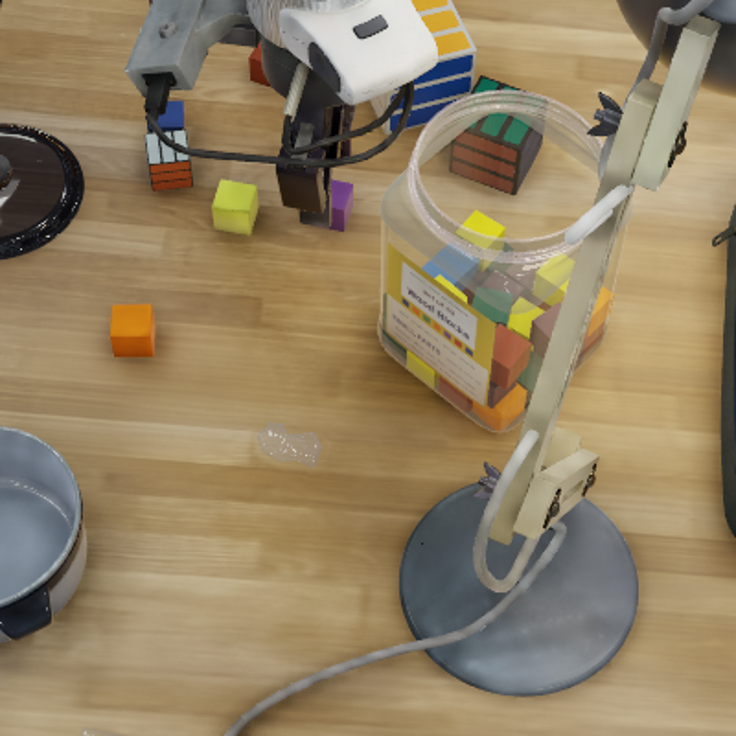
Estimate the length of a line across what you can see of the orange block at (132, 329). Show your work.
True size ≈ 3.4 cm
Opposite edges: (132, 305), (132, 356)
Size in the image = 356 − 305 = 51 px
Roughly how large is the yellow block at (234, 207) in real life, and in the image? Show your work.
True size ≈ 3.5 cm
Opposite edges: (231, 231), (239, 182)
Size in the image = √((239 − 231)² + (231 − 182)²) = 50 px
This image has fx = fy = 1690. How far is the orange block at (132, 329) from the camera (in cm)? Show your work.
Depth = focal length × true size / size in the image = 1690 × 3.4 / 51 = 112.7 cm
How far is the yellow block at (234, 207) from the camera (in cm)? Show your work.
Depth = focal length × true size / size in the image = 1690 × 3.5 / 50 = 118.3 cm
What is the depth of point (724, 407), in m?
1.137
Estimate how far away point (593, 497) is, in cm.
110.9
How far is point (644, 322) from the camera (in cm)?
118.8
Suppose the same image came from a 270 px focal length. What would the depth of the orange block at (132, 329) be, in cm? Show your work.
Depth = focal length × true size / size in the image = 270 × 3.4 / 51 = 18.0 cm
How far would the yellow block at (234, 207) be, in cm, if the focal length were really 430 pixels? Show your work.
Depth = focal length × true size / size in the image = 430 × 3.5 / 50 = 30.1 cm
